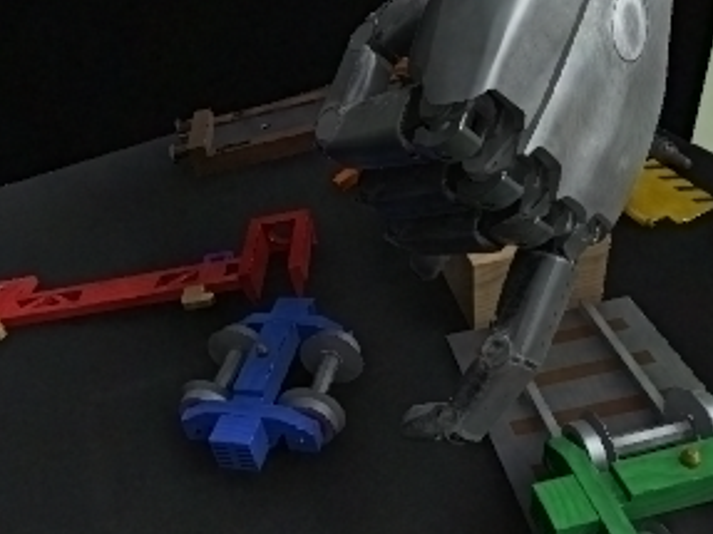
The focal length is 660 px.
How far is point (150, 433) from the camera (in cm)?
38.0
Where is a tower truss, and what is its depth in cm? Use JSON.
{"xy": [122, 294], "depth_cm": 46.1}
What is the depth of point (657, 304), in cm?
38.7
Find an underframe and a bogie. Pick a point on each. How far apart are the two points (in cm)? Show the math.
Underframe: pixel (277, 137), depth ≈ 60.0 cm
Bogie: pixel (249, 433), depth ≈ 32.0 cm
Offset across the image ≈ 24.1 cm
Depth offset = 60.0 - 32.0 = 28.0 cm
Straight-line distance = √(offset across the image² + depth offset²) = √(24.1² + 28.0²) = 36.9 cm
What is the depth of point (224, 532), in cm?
32.1
